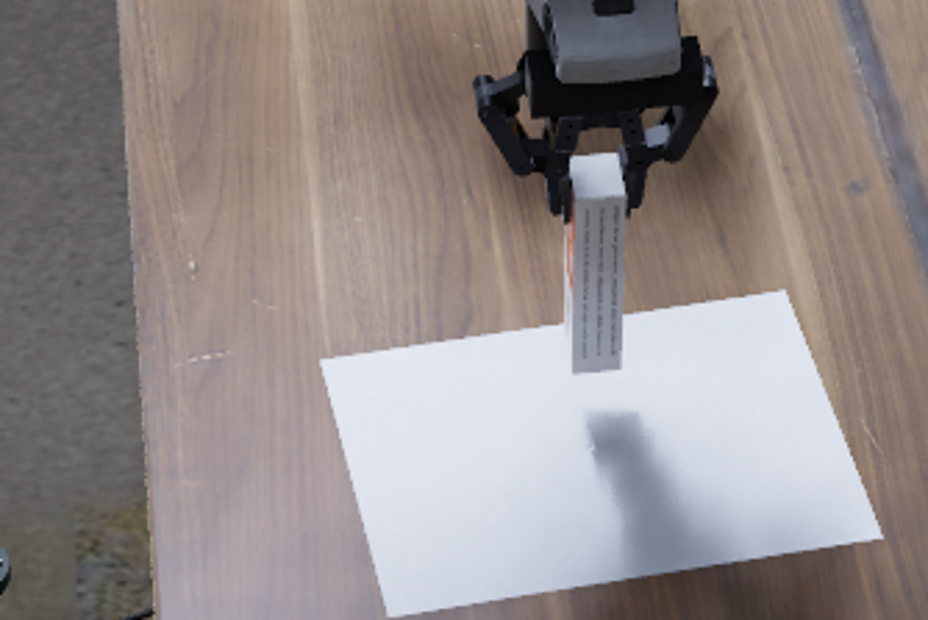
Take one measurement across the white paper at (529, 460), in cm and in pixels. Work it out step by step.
True size ≈ 28.0 cm
Endpoints: (353, 489), (833, 411)
Size in the image = √((833 - 353)² + (489 - 411)²) = 486 px
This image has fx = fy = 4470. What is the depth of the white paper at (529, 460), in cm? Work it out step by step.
Depth = focal length × true size / size in the image = 4470 × 28.0 / 486 = 257.5 cm
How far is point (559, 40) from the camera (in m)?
2.274
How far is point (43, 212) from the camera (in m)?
4.083
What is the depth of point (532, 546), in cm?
247.5
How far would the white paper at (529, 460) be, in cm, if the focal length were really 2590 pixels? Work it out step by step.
Depth = focal length × true size / size in the image = 2590 × 28.0 / 486 = 149.2 cm
